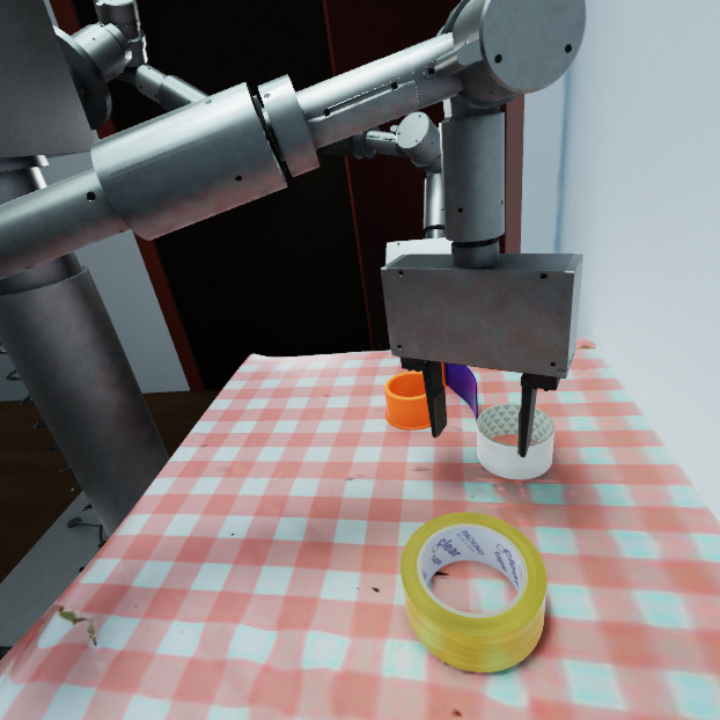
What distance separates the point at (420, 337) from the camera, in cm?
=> 38.5 centimeters
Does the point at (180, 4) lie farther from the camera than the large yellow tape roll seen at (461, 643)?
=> Yes
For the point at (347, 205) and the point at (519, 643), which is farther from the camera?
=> The point at (347, 205)
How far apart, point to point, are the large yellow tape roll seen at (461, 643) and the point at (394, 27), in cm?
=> 114.1 centimeters
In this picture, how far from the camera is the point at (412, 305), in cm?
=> 37.4 centimeters
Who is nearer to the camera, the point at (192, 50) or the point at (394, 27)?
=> The point at (394, 27)
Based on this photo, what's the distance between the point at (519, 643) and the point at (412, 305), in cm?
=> 25.9 centimeters
